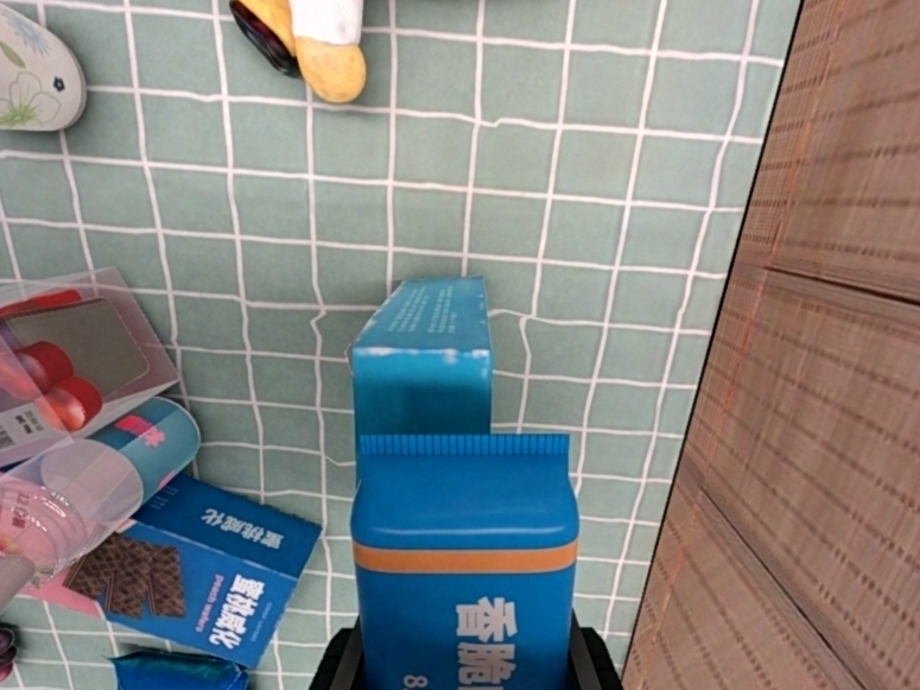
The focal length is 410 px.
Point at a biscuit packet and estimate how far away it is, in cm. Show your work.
Position in the image: (486, 644)
Edge pixels: (359, 611), (572, 611)
Size in the image = 572 - 359 = 213 px
Real size: about 4.9 cm
Depth = focal length * real size / size in the image = 410 * 4.9 / 213 = 9.4 cm
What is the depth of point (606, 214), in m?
0.251
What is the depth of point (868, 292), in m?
0.568
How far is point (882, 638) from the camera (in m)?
0.524
